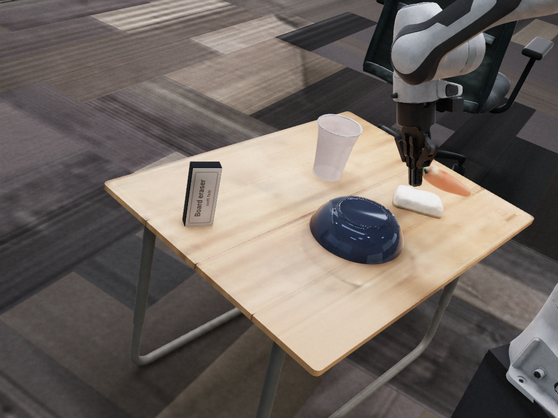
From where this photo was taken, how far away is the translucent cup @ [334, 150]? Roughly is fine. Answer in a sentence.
The camera is 1.4 metres from the translucent cup @ [334, 150].
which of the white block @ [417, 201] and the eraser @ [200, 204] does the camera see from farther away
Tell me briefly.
Farther: the white block
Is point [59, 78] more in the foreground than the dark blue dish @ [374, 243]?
no
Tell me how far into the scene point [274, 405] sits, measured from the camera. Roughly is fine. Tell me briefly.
Approximately 1.5 metres.
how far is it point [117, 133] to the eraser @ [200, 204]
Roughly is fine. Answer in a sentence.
They're about 1.4 metres apart.
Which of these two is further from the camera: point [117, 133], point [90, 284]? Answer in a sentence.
Point [117, 133] is the more distant one.
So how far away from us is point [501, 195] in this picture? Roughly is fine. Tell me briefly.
2.7 metres or so.
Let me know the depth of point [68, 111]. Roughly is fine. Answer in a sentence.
I'd say 2.5 metres.
